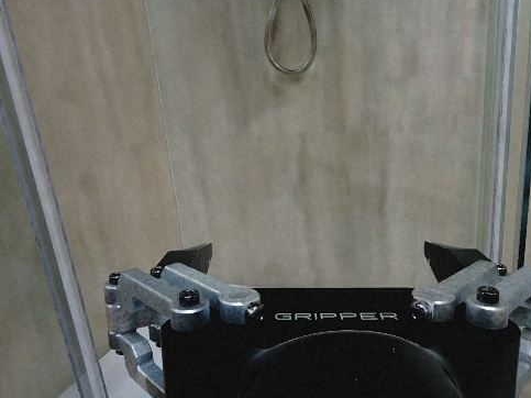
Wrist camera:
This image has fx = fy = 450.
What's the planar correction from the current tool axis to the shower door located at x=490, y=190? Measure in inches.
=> In the gripper frame, pointing the fingers straight at the shower door located at x=490, y=190 calls for a shift of 9.5 inches right and 1.5 inches down.
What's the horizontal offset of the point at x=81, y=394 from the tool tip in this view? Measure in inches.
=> It comes to 7.9 inches left.
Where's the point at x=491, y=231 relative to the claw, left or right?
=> Right, I think.
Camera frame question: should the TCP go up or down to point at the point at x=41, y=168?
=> The answer is up.
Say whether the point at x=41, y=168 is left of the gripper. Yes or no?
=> yes
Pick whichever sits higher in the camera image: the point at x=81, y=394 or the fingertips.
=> In the camera image, the fingertips appear higher than the point at x=81, y=394.
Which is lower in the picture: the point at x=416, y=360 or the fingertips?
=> The point at x=416, y=360 is lower in the picture.
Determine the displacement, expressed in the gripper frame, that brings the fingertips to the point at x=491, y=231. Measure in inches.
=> Using the gripper's own axes, the move from the fingertips to the point at x=491, y=231 is 9.7 inches right, 3.6 inches down and 13.4 inches forward.
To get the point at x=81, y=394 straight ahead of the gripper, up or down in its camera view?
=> Needs to go down.
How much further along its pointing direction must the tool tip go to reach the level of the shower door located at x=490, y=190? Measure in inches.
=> The shower door located at x=490, y=190: 13.3 inches.
